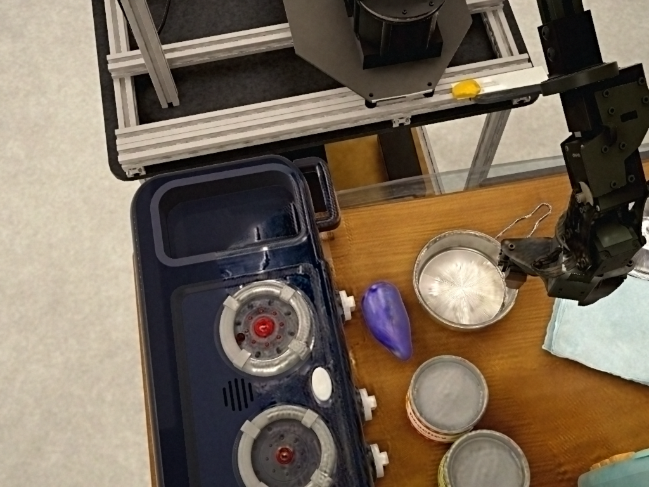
How far does the camera sit from the white stove button located at (317, 382)? Answer: roughly 25.9 inches
Length of the straight line joining the stove knob located at (365, 399) and the dark blue toy stove located at (237, 242)? Answer: roughly 7.9 inches
How far from the purple eggplant located at (378, 312) is pixel (253, 13)? Answer: roughly 17.2 inches
How far into the scene is pixel (257, 428), counting from the camera? Answer: roughly 25.2 inches
In this photo, does the purple eggplant located at (378, 312) lie less than 46 inches from the point the shot was taken from? (Y/N) Answer: Y
Estimate the camera's range to the stove knob located at (365, 399). Answer: roughly 26.2 inches
So how far is the silver saucepan located at (451, 297) from the white stove button located at (317, 382)? Answer: roughly 6.4 inches
how far is it pixel (533, 230) to pixel (140, 171) Answer: roughly 16.6 inches
